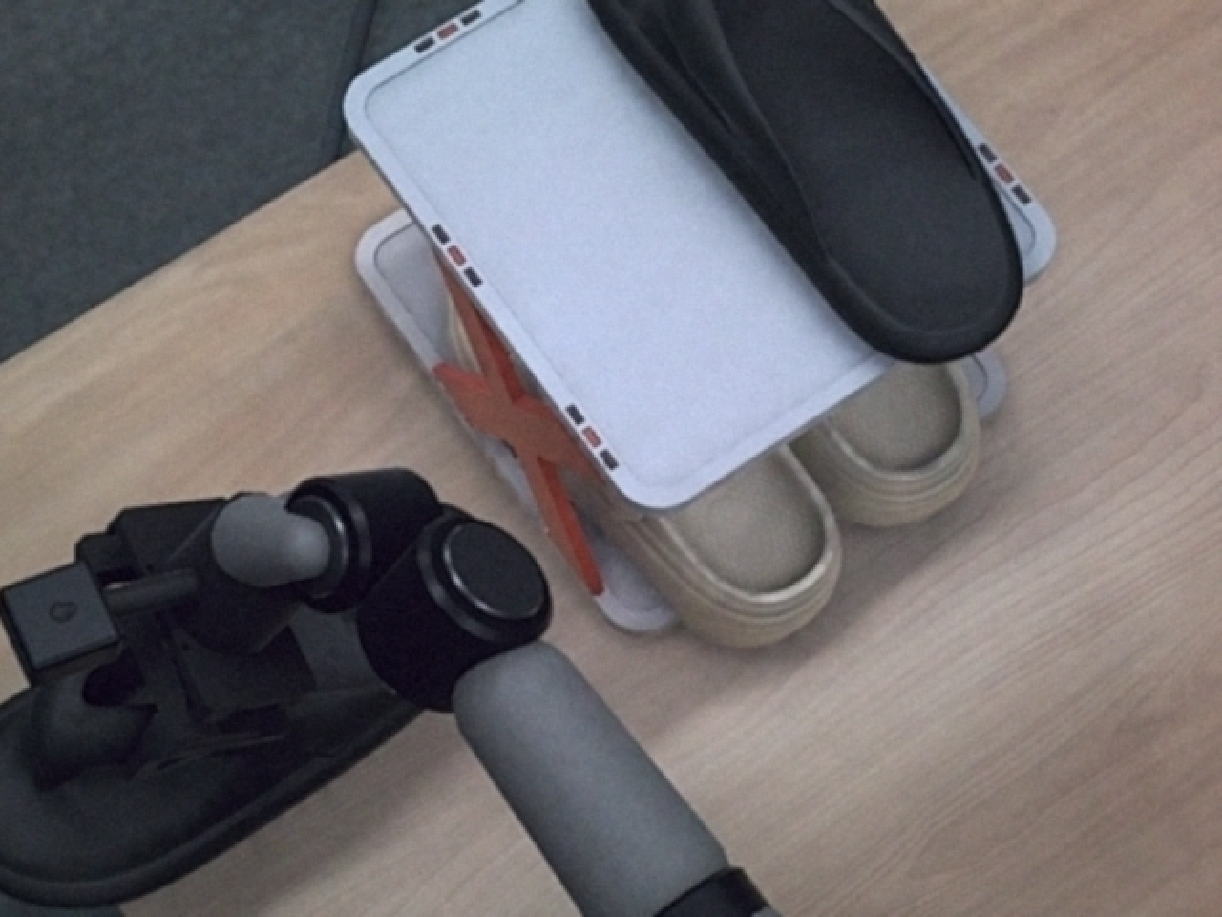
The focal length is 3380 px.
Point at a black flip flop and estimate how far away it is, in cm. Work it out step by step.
Position in the image: (829, 146)
Endpoints: (748, 205), (920, 63)
Span in the image = √((920 - 748)² + (205 - 63)²) = 223 px
Physical span ≈ 10.0 cm
Distance = focal length × physical span / span in the image = 3380 × 10.0 / 223 = 151.6 cm
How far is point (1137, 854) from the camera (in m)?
1.611
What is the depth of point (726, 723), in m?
1.637
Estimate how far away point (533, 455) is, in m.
1.599
